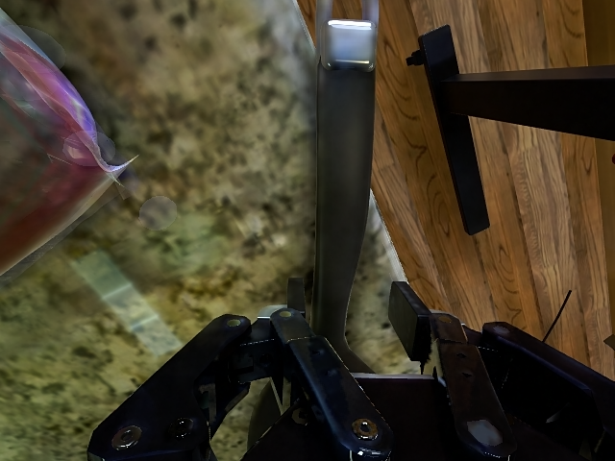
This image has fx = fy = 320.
depth at the spatula seen at column 339, row 185 (cm): 13.5
depth at pixel column 10, row 204 (cm): 9.7
depth at pixel column 435, row 263 (cm): 124.5
depth at pixel column 208, row 129 (cm): 13.6
depth at pixel column 458, row 224 (cm): 118.2
depth at pixel column 507, row 135 (cm): 106.0
